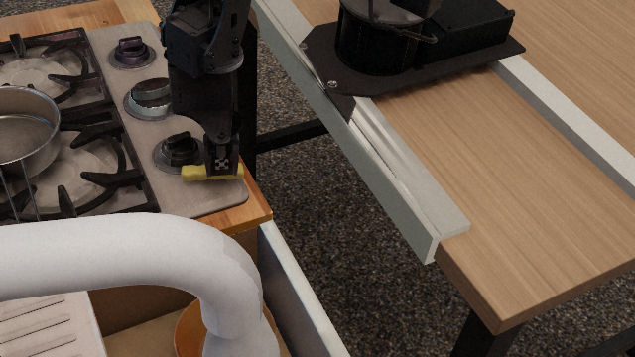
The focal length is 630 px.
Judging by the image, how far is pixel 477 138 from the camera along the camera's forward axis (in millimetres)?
640

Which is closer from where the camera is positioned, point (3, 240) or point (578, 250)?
point (3, 240)

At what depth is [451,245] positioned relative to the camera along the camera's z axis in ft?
1.77

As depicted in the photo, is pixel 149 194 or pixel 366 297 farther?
pixel 366 297

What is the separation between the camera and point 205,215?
54.0 centimetres

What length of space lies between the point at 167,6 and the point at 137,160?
1.28 meters

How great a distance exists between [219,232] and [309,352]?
1.016ft

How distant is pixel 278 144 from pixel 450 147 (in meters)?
0.59

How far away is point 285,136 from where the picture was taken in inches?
46.10

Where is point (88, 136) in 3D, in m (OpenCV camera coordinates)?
(-0.199, -0.037, 0.554)

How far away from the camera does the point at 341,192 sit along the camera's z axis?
51.02 inches

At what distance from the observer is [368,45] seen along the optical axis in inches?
25.40

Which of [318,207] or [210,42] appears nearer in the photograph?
[210,42]

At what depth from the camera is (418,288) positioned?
3.766ft

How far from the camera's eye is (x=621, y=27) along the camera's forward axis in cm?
81.0

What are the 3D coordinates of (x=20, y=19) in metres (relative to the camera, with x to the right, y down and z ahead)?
(-0.337, -0.180, 0.719)

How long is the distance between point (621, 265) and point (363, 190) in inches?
30.74

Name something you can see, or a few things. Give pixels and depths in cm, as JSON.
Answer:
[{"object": "tap spout", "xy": [224, 297], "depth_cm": 23.7}, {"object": "knob", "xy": [183, 151], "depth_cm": 55.6}, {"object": "silver metal pot", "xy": [31, 146], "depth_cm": 53.8}]
